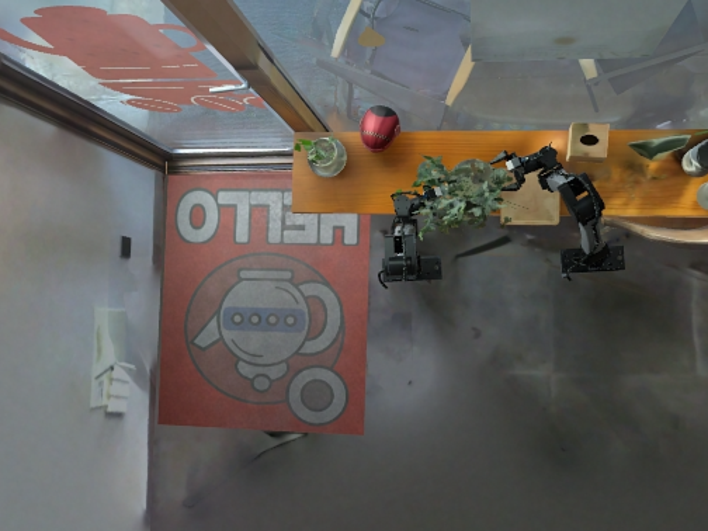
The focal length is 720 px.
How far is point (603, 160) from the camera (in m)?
2.444
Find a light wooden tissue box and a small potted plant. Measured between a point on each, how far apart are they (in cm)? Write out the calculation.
Light wooden tissue box: pixel (587, 142), depth ≈ 248.9 cm
Small potted plant: pixel (322, 146), depth ≈ 254.9 cm
Gap across the image ≈ 92.1 cm
Depth gap = 254.9 - 248.9 = 6.0 cm
Distance = sqrt(gap across the image^2 + depth gap^2) = sqrt(92.1^2 + 6.0^2) = 92.3 cm
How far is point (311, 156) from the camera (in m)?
2.456
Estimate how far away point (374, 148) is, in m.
2.520
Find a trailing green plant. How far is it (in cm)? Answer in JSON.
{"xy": [483, 186], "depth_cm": 232.0}
